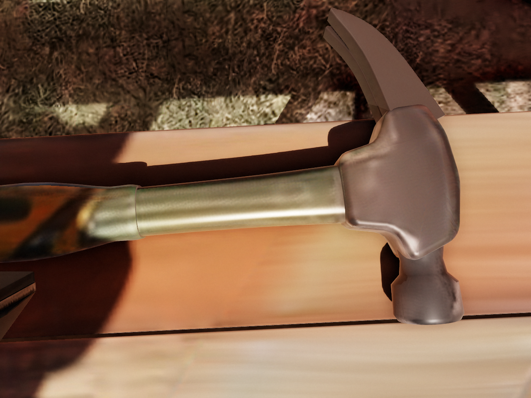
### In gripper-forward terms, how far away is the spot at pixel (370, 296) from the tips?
4.4 cm

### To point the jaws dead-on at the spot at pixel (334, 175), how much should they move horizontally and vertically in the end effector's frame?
11.5 cm to the right / 1.6 cm down

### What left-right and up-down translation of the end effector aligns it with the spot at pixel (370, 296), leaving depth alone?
13.5 cm to the right / 7.4 cm down

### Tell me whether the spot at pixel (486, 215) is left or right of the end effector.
right

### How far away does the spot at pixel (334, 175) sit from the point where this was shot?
18.3 cm

